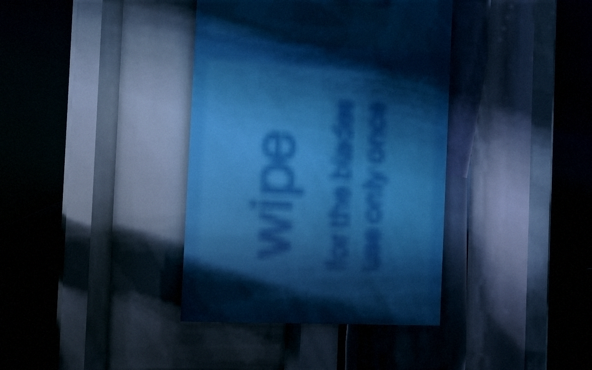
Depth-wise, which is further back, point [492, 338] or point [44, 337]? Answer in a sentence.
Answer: Out of point [492, 338] and point [44, 337], the one further from the camera is point [492, 338].
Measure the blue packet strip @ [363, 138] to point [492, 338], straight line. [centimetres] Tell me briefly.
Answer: Straight-line distance, the blue packet strip @ [363, 138] to point [492, 338]: 5.6 centimeters.
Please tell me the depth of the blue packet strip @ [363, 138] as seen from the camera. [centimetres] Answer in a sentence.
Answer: The camera is separated from the blue packet strip @ [363, 138] by 8.5 centimeters.
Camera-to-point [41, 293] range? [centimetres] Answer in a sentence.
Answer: The image puts point [41, 293] at a depth of 8.2 centimeters.
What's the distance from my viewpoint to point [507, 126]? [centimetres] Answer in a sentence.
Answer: From the viewpoint of this photo, point [507, 126] is 9.7 centimeters away.
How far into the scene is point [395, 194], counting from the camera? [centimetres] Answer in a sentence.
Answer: Point [395, 194] lies at roughly 8.5 centimeters from the camera.
